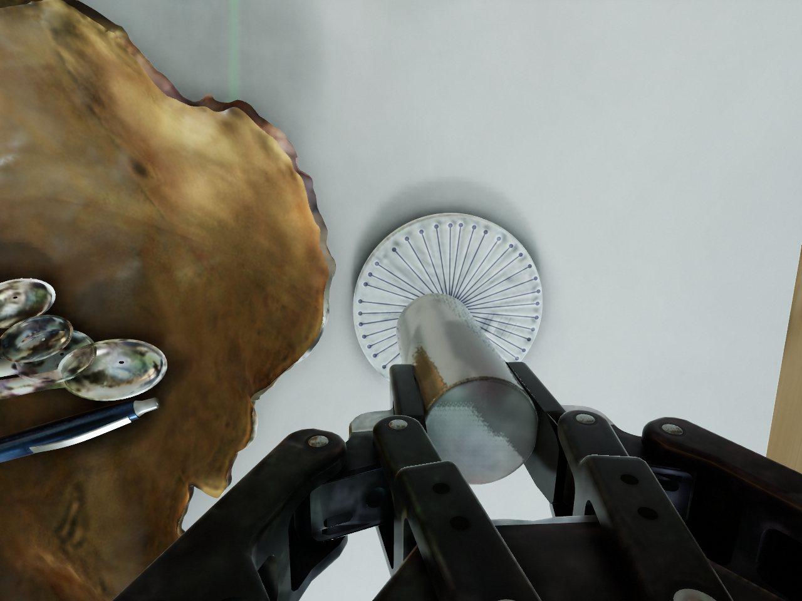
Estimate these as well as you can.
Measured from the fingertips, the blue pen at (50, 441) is 8.2in away.
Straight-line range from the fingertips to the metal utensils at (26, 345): 8.3in.
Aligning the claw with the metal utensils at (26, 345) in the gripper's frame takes 7.4in left and 0.6in down.
